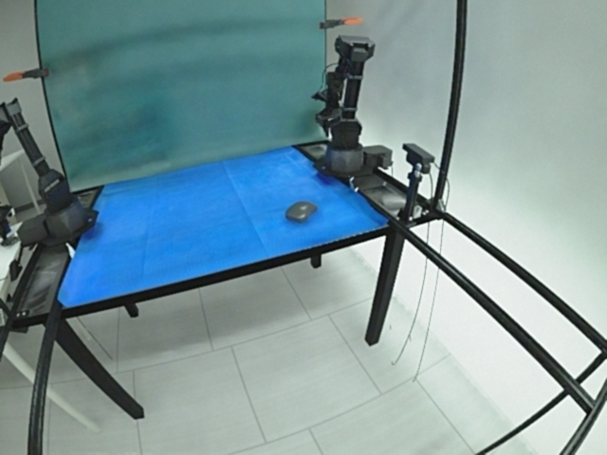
Estimate depth: the mouse at x=291, y=213. Report lengths in cm. Return JSON. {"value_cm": 77}
Point x=105, y=69 is how far from the camera in cm? Return JSON. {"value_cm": 83}
Is point x=76, y=280 nearer the camera than point x=432, y=58 is? Return JSON. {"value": true}
Looking at this photo, would you say point x=533, y=348 is nearer to the camera than point x=217, y=48? Return JSON. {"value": true}
